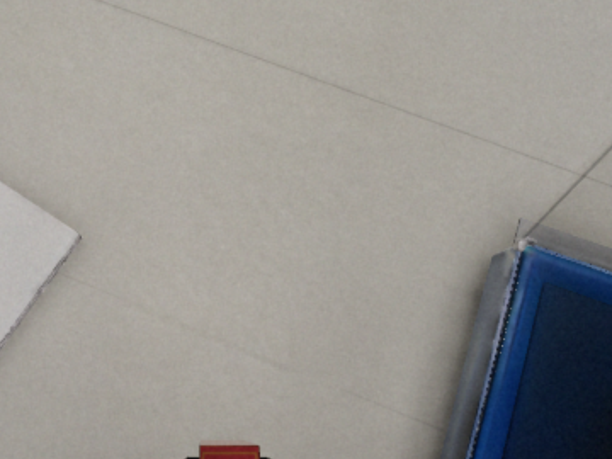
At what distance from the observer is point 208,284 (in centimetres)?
18.8

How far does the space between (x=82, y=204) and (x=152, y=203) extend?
0.02m

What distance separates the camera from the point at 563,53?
0.747 feet

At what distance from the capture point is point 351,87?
0.695ft

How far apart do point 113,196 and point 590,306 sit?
0.461 ft

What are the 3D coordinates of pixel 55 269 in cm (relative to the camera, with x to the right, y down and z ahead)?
(-7.5, 1.2, 17.8)

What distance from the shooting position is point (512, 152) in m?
0.21

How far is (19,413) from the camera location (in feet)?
0.56

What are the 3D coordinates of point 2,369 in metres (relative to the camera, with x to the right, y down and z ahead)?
(-0.088, 0.041, 0.171)

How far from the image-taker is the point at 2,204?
0.18 metres

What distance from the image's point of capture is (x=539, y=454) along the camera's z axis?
0.17m

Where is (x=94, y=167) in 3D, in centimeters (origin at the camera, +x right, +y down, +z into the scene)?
(-6.7, -2.0, 19.0)

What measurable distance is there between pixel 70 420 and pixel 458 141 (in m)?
0.15

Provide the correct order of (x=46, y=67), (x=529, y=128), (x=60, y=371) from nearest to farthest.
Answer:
1. (x=60, y=371)
2. (x=46, y=67)
3. (x=529, y=128)

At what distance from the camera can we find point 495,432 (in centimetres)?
17.4

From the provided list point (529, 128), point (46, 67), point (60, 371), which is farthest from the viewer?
point (529, 128)

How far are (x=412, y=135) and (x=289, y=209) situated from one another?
0.05 metres

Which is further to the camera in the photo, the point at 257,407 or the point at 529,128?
the point at 529,128

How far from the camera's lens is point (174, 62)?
20.4cm

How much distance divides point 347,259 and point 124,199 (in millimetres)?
71

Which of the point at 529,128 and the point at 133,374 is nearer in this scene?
the point at 133,374

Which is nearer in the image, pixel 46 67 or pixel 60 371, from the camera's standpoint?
pixel 60 371

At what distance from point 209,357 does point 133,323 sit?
0.03m
